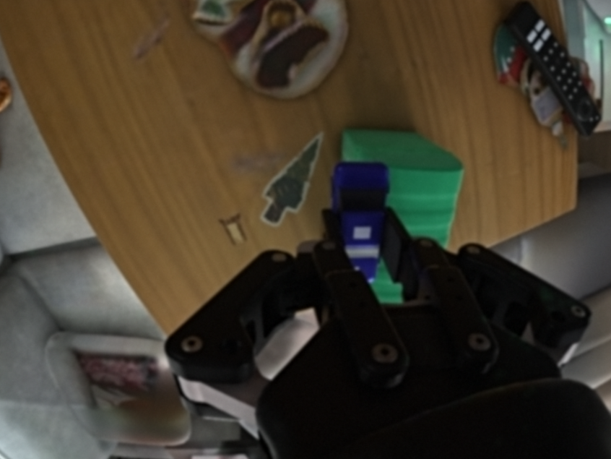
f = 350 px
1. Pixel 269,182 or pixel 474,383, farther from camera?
Pixel 269,182.
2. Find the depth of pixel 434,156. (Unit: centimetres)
21.5 centimetres.
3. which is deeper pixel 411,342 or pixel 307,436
Pixel 411,342.
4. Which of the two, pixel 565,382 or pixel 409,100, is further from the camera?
Pixel 409,100.
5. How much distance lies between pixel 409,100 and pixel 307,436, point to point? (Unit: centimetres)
26.5 centimetres.
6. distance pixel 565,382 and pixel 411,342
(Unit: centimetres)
4.5 centimetres.
